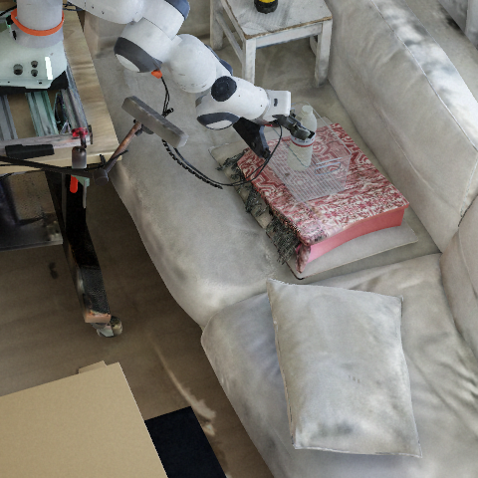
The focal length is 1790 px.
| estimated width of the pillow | 0.31 m |
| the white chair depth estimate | 4.97 m |
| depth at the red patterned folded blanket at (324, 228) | 4.66 m |
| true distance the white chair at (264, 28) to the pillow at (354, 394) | 1.19 m |
